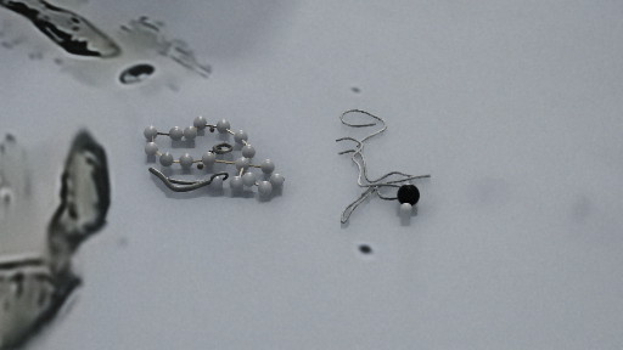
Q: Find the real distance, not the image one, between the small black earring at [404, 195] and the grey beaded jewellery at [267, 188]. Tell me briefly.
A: About 39 mm apart.
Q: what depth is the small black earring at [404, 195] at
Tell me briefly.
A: About 680 mm.
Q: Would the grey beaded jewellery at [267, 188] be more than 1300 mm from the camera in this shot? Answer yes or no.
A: No.
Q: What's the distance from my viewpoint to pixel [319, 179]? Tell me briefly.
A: Close to 697 mm.
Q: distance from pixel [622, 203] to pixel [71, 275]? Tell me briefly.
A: Close to 156 mm.
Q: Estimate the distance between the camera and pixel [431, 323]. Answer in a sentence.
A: Pixel [431, 323] sits about 642 mm away.
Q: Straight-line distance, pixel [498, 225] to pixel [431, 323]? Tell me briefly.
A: About 48 mm apart.
